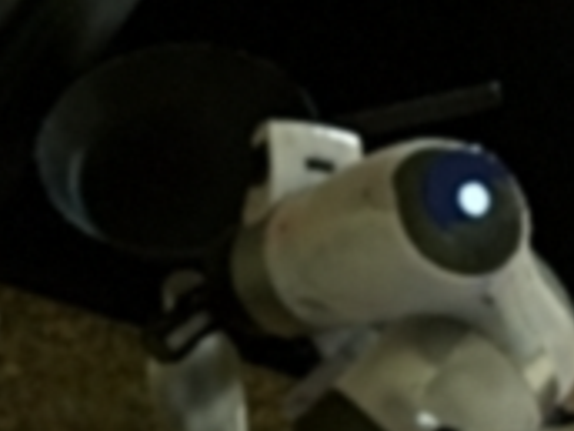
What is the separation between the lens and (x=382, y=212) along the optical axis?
0.608 m

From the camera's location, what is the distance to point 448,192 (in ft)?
1.996

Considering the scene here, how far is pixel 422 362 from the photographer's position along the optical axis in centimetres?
63.5

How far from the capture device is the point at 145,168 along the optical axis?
1.277m

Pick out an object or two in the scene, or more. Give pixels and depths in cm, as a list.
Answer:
- translucent bottle (185, 425): 97.9 cm
- frying pan (151, 138): 130.5 cm

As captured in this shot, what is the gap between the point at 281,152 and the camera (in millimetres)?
743

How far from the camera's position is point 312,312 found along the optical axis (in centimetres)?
69.5

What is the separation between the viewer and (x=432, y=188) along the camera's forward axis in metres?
0.604
